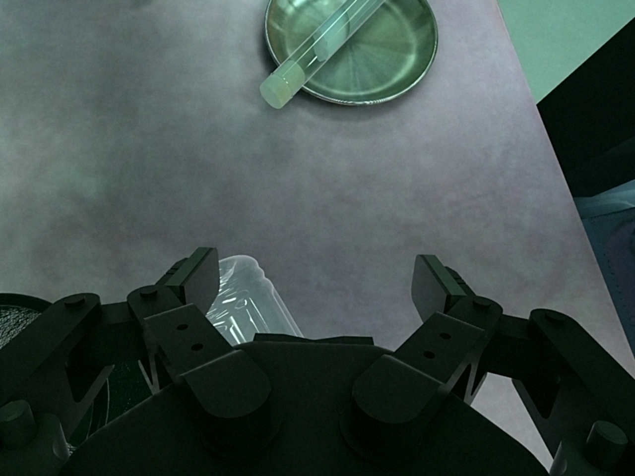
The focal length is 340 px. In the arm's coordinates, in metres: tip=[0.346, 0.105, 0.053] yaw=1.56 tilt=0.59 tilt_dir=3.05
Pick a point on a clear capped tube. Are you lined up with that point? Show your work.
Clear capped tube: at (317, 56)
Where the gripper would land: (309, 283)
Error right in the picture ≈ -0.002 m
Error up in the picture ≈ 0.158 m
Picture right, in the arm's axes = (cos(yaw), sin(yaw)) = (cos(1.56), sin(1.56)) = (0.011, 1.000)
Picture up, in the arm's axes = (-sin(yaw), cos(yaw)) = (-1.000, 0.011)
Move = error right × picture right + error up × picture up = -0.002 × (0.011, 1.000) + 0.158 × (-1.000, 0.011) = (-0.158, 0.000) m
Target = tip + move = (0.346, 0.105) + (-0.158, 0.000) = (0.188, 0.105) m
Distance to move = √((-0.158)² + 0.000²) = 0.158 m
Lined up (within 0.02 m)? 0.158 ≥ 0.02, so no
